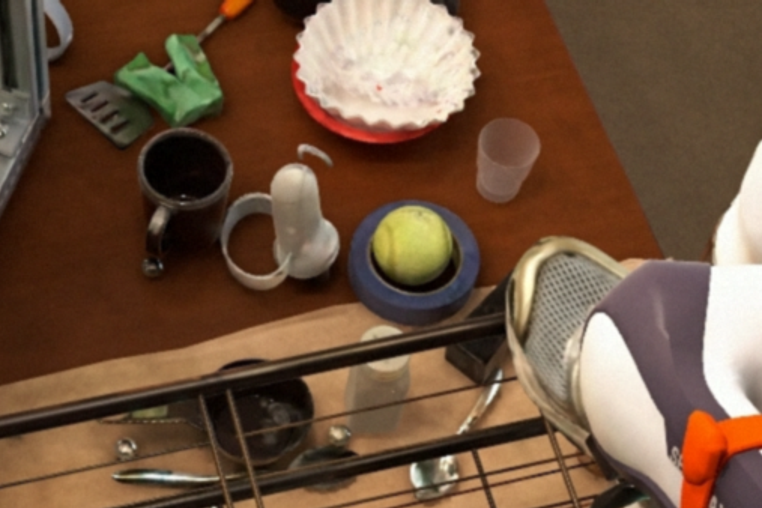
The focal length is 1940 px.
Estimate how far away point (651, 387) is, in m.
0.793
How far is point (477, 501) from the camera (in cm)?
153.8
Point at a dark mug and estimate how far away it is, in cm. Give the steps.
Location: (181, 208)
Edges: (181, 127), (192, 255)
Apparent size = sqrt((192 - 181)^2 + (255 - 127)^2) = 128 px
Actual size ≈ 10.8 cm
Depth = focal length * actual size / apparent size = 1940 * 10.8 / 128 = 163.7 cm
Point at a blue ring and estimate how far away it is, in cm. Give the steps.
Location: (454, 298)
Edges: (350, 247), (476, 279)
Apparent size = sqrt((476 - 350)^2 + (279 - 247)^2) = 130 px
Actual size ≈ 10.7 cm
Depth = focal length * actual size / apparent size = 1940 * 10.7 / 130 = 159.7 cm
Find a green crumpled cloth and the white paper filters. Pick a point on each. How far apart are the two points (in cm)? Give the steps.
Green crumpled cloth: at (178, 110), depth ≈ 166.7 cm
White paper filters: at (364, 59), depth ≈ 171.2 cm
Offset in the image plane ≈ 16.8 cm
Depth offset = 171.2 - 166.7 = 4.5 cm
Distance = sqrt(offset in the image plane^2 + depth offset^2) = sqrt(16.8^2 + 4.5^2) = 17.4 cm
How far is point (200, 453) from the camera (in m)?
1.536
